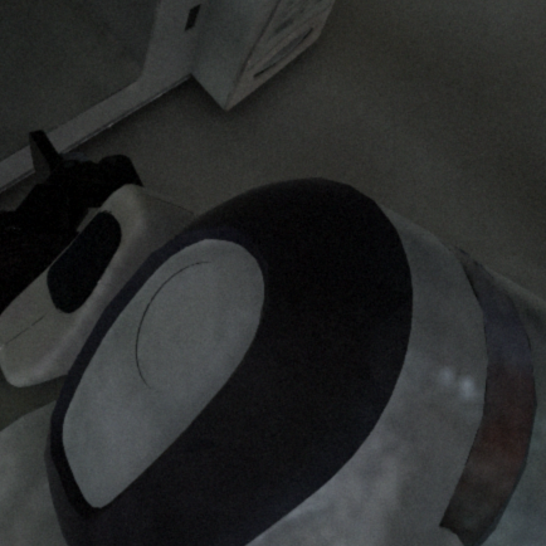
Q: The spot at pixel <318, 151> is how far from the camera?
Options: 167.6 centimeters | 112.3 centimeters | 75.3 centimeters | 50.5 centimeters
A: 75.3 centimeters
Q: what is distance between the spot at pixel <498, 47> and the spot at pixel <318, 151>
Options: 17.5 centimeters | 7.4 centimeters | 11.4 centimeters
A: 17.5 centimeters
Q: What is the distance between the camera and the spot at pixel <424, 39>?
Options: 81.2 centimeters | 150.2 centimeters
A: 81.2 centimeters
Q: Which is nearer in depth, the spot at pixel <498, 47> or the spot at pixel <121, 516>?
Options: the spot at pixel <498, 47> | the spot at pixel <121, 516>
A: the spot at pixel <121, 516>
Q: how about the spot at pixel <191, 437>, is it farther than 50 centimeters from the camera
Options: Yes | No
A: No
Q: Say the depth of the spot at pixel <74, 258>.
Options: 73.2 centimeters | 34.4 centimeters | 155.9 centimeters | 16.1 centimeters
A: 34.4 centimeters
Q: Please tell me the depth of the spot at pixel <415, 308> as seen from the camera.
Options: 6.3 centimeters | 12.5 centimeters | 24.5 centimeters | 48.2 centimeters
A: 24.5 centimeters
